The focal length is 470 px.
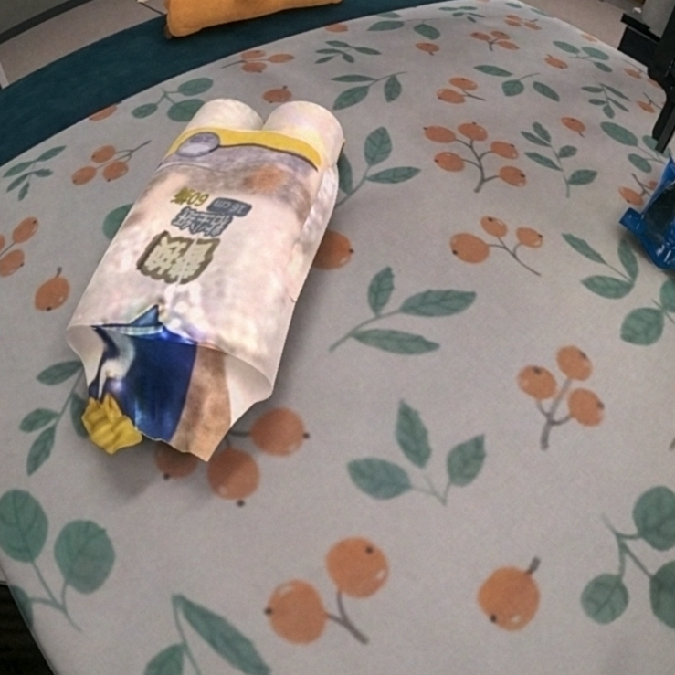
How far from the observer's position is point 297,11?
17.37 inches

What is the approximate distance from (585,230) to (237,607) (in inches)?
10.79

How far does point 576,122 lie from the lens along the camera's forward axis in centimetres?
32.3

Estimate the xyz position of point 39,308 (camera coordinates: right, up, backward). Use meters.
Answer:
(-0.170, 0.016, -0.233)

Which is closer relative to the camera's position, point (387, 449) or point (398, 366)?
point (387, 449)

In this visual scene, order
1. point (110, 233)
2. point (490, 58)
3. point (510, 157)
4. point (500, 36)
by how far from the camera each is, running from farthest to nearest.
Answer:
point (500, 36), point (490, 58), point (510, 157), point (110, 233)

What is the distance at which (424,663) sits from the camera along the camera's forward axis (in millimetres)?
146

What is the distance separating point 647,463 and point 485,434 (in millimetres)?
82

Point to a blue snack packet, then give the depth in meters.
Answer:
[661,220], 0.239 meters

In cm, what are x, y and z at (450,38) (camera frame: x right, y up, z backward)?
(10.7, 30.0, -40.0)

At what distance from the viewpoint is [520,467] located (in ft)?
0.608

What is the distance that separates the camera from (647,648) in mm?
138

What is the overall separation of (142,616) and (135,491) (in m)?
0.053

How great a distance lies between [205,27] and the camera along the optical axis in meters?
0.425

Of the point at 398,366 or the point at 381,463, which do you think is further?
the point at 398,366

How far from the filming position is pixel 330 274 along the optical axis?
0.786 ft

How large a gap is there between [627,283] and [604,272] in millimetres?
16

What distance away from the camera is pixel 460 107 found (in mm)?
326
